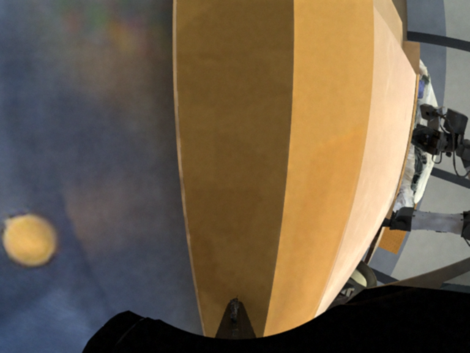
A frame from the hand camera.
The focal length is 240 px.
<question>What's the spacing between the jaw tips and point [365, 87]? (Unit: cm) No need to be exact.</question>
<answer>The separation between the fingertips and point [365, 87] measures 13cm.</answer>
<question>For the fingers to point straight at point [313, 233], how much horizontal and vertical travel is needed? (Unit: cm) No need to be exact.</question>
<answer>The sideways and vertical offset from the gripper's axis to point [313, 233] is 3cm right and 4cm up.</answer>
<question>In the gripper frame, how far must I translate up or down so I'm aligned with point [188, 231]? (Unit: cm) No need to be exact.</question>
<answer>In the gripper frame, the vertical correction needed to align with point [188, 231] is 3cm up.</answer>
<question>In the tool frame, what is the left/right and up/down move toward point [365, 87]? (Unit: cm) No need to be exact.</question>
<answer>The in-plane displacement from the gripper axis to point [365, 87] amounts to 7cm right and 10cm up.</answer>
